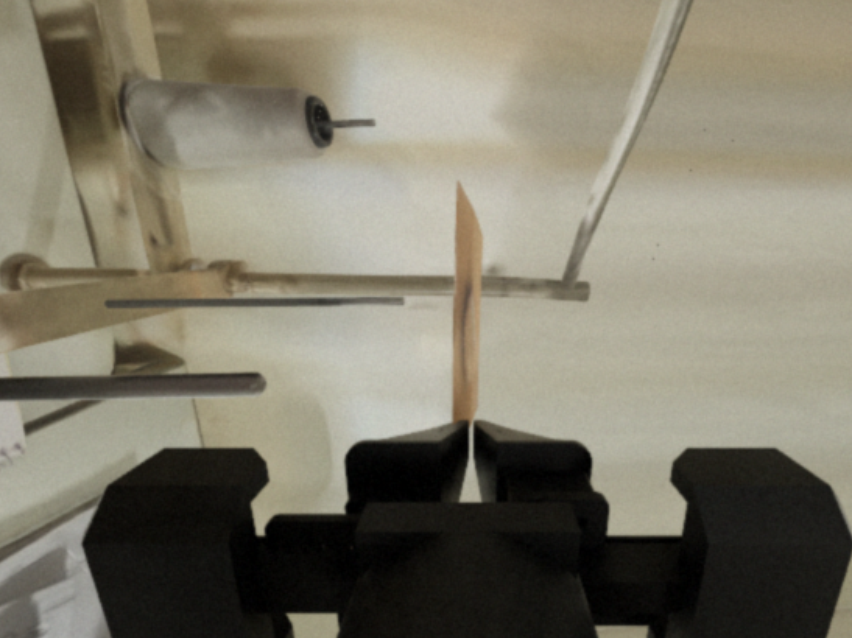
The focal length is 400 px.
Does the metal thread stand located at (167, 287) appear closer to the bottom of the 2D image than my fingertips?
No
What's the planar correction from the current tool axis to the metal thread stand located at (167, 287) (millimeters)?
Left by 186 millimeters; up by 60 millimeters
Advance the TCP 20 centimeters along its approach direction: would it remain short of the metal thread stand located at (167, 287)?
No
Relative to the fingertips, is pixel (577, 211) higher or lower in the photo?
Higher
